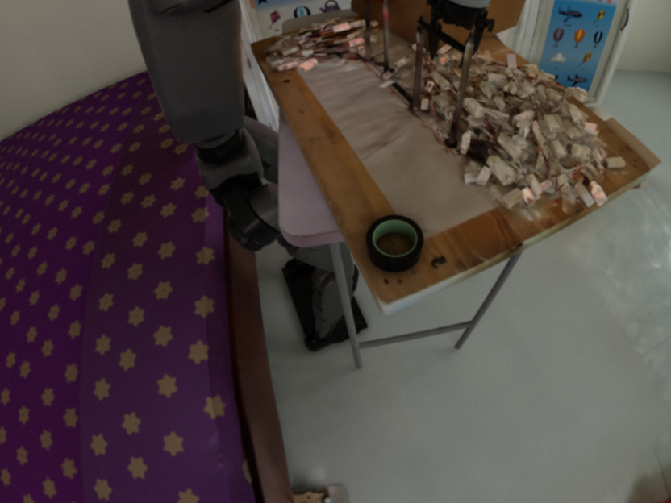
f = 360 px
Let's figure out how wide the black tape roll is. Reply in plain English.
My estimate is 52 mm.
